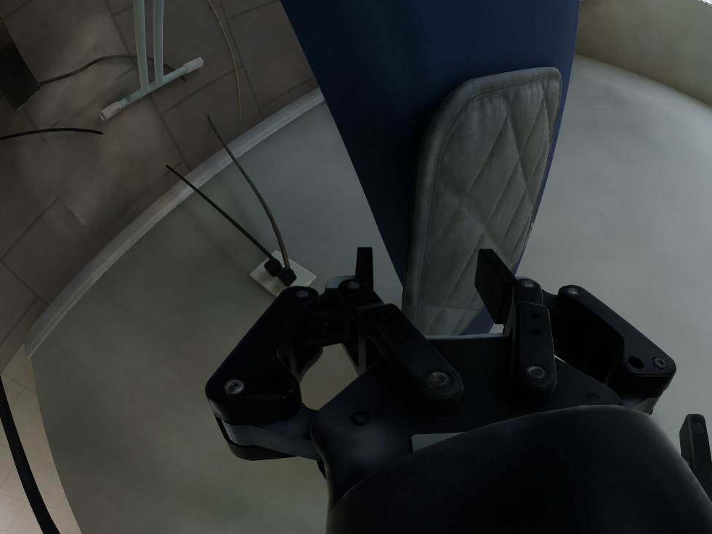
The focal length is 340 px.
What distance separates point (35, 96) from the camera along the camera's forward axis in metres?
0.47

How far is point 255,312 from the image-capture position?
56.6 cm

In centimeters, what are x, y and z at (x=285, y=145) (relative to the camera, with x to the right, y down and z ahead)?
(-20.0, -34.4, 91.0)

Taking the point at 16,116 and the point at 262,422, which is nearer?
the point at 262,422

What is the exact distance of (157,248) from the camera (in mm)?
740

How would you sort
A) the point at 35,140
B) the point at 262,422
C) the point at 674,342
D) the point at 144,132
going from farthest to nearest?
1. the point at 144,132
2. the point at 35,140
3. the point at 674,342
4. the point at 262,422

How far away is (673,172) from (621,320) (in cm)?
90.4

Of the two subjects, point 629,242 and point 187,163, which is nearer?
point 629,242

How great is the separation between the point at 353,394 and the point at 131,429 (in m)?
0.60

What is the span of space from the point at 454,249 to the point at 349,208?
532 millimetres

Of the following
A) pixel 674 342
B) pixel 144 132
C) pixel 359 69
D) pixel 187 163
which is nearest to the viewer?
pixel 359 69

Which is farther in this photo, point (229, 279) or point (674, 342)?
point (229, 279)

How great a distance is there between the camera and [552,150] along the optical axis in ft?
0.99

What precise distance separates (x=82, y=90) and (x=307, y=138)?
635 mm

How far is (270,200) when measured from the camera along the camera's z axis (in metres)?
0.75

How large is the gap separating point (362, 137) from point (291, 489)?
1.398ft

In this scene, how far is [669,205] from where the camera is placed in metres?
0.52

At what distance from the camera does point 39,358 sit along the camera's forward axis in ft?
1.96

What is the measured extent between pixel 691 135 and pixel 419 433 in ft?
4.29

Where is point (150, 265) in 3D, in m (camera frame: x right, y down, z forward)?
(-0.486, -0.002, 0.706)

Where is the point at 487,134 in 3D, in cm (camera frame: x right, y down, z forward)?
(5.8, -5.8, 13.5)

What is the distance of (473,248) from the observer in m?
0.19

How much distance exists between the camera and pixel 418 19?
9.1 cm
